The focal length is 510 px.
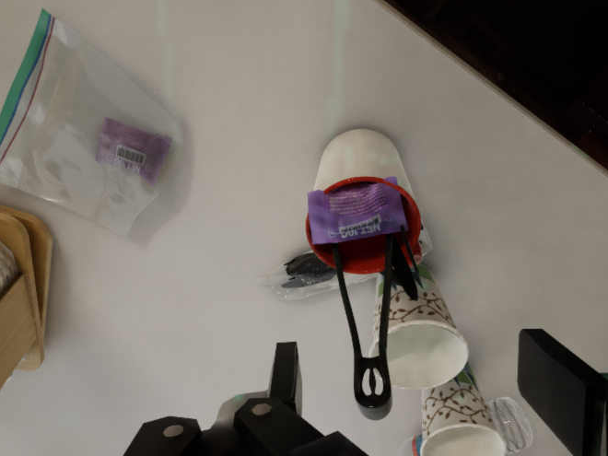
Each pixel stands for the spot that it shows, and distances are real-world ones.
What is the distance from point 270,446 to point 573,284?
53.0 cm

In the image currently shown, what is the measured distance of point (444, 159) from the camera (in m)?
0.469

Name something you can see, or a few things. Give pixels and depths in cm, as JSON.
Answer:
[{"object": "black spoon", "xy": [406, 274], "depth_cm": 38.1}, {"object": "purple packet", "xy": [362, 220], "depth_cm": 36.6}, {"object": "clear zip bag", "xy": [84, 116], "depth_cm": 44.3}]

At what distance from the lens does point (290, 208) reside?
1.664 ft

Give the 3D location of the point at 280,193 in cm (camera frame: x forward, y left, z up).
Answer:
(49.9, 2.3, 3.3)

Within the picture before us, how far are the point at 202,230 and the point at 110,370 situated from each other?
0.263 meters

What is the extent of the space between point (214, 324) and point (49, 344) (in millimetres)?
215

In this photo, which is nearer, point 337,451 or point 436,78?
point 337,451

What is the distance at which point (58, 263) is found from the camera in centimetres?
56.2

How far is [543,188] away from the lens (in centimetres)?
47.8

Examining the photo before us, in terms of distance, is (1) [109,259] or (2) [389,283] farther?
(1) [109,259]

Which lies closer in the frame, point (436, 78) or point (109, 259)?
point (436, 78)

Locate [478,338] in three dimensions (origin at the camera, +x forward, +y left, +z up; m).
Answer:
(0.588, -0.205, -0.130)

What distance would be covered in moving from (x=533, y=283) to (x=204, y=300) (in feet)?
1.194

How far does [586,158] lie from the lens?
46.1 centimetres

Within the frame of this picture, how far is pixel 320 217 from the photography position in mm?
379

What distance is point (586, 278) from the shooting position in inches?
20.96

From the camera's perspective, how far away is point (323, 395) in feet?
2.157
